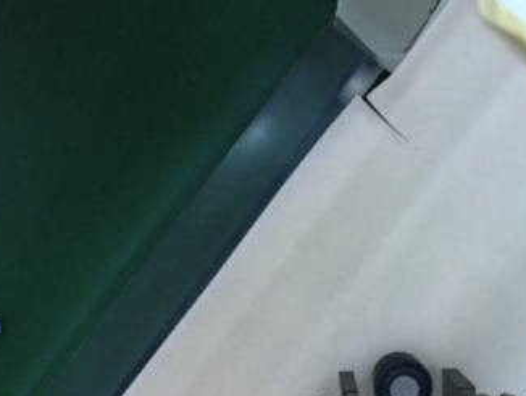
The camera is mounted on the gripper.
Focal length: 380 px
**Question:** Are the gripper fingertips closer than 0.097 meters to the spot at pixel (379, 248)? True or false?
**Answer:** True

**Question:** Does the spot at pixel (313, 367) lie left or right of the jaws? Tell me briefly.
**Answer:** Hmm, left.

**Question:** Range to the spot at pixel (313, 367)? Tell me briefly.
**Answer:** Depth: 0.197 meters.

